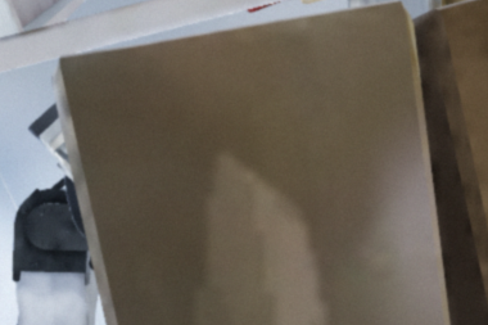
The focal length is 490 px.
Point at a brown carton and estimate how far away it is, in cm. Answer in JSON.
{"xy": [218, 140], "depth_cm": 8.1}
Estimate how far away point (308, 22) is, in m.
0.080
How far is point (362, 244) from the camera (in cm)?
8.4
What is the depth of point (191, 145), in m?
0.080
